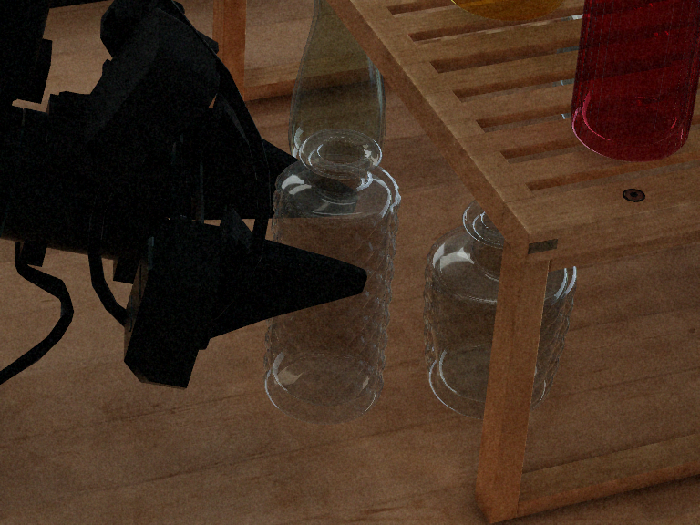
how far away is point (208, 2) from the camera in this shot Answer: 147 centimetres.
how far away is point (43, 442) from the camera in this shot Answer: 113 centimetres.
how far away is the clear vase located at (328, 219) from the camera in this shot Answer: 102 centimetres.
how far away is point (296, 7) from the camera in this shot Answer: 147 centimetres.
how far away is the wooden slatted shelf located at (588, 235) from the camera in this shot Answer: 102 centimetres.
